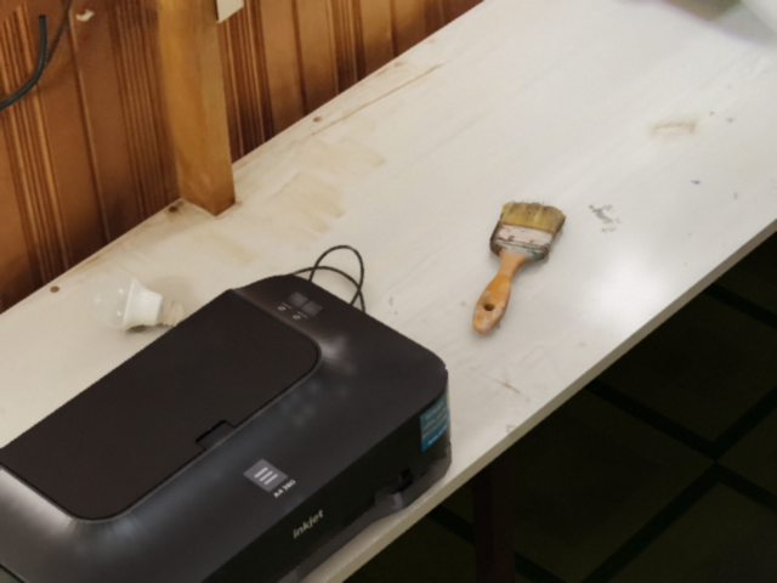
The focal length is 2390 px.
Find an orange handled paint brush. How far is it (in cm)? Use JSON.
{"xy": [522, 230], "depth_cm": 248.2}
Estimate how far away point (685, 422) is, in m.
3.279
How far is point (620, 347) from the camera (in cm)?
236.9
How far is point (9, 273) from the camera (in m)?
2.469
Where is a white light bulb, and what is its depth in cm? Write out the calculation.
Pixel: (135, 309)
Endpoints: (91, 303), (179, 303)
Size in pixels = 179 - 91 = 88 px
Physical size ≈ 8.9 cm
Depth = focal length * physical size / size in pixels = 2390 * 8.9 / 88 = 241.7 cm
